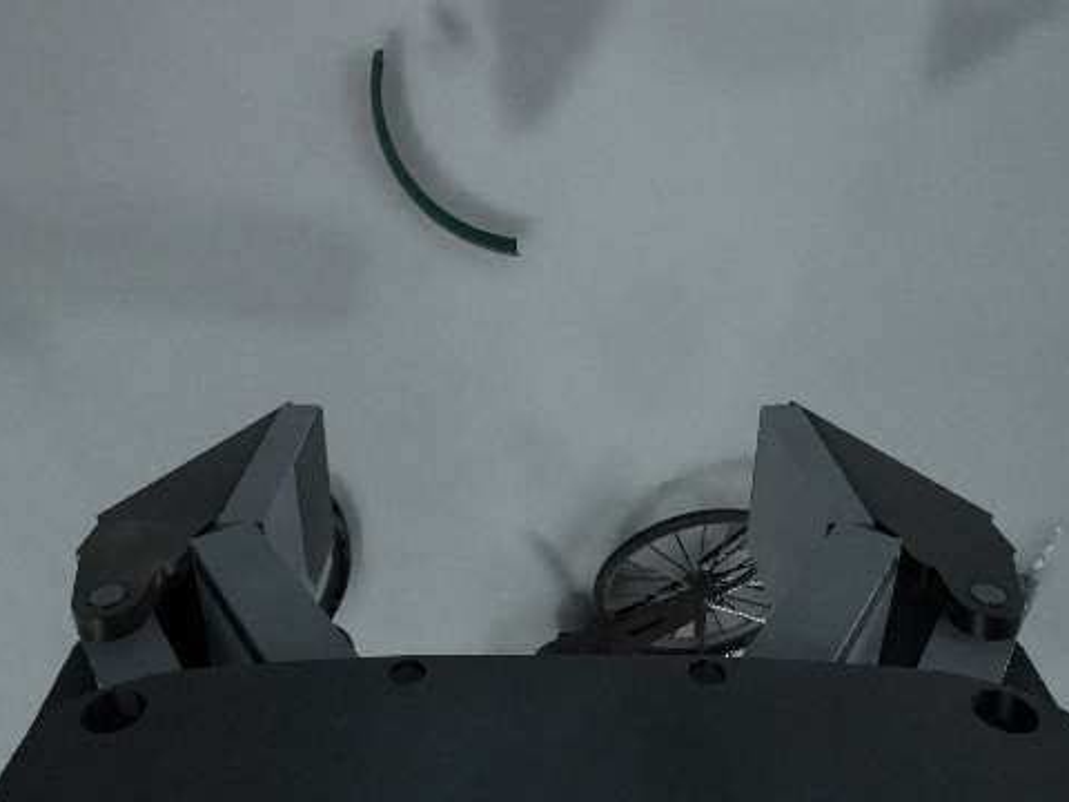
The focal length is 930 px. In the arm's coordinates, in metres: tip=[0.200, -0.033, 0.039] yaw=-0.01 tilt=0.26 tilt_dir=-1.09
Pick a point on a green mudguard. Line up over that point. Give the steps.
Green mudguard: at (404, 181)
Where the gripper would land: (499, 259)
Error right in the picture: about -0.020 m
Error up in the picture: about 0.025 m
Picture right, in the arm's axes = (cos(yaw), sin(yaw)) = (cos(-0.01), sin(-0.01)) = (1.000, -0.010)
Picture up, in the arm's axes = (-sin(yaw), cos(yaw)) = (0.010, 1.000)
Move = error right * picture right + error up * picture up = -0.020 * (1.000, -0.010) + 0.025 * (0.010, 1.000) = (-0.020, 0.025) m
Goal = tip + move = (0.200, -0.033) + (-0.020, 0.025) = (0.180, -0.008) m
Length of the move = sqrt((-0.020)^2 + 0.025^2) = 0.032 m
Lined up before the move (within 0.02 m)? 0.032 >= 0.02, so no
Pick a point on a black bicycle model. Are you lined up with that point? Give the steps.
Black bicycle model: at (613, 633)
Where the gripper would land: (499, 259)
Error right in the picture: about 0.032 m
Error up in the picture: about -0.123 m
Picture right, in the arm's axes = (cos(yaw), sin(yaw)) = (cos(-0.01), sin(-0.01)) = (1.000, -0.010)
Picture up, in the arm's axes = (-sin(yaw), cos(yaw)) = (0.010, 1.000)
Move = error right * picture right + error up * picture up = 0.032 * (1.000, -0.010) + (-0.123) * (0.010, 1.000) = (0.031, -0.123) m
Goal = tip + move = (0.200, -0.033) + (0.031, -0.123) = (0.231, -0.156) m
Length of the move = sqrt(0.031^2 + (-0.123)^2) = 0.127 m
Lined up (within 0.02 m)? 0.127 >= 0.02, so no
